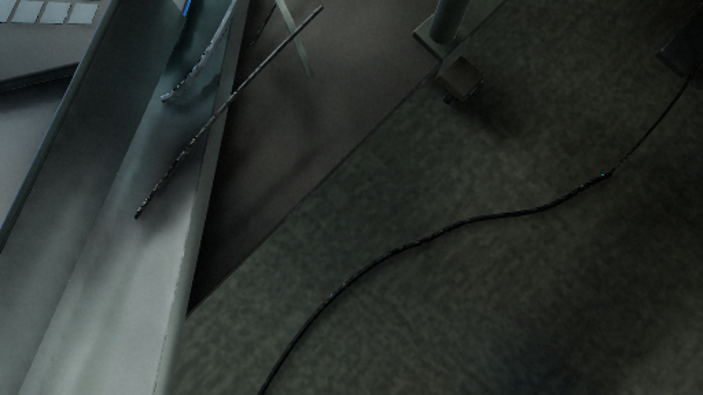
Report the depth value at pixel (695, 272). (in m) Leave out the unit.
1.69
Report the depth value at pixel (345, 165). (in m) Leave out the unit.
1.70
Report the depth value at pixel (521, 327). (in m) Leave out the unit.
1.64
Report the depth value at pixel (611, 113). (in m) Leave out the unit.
1.77
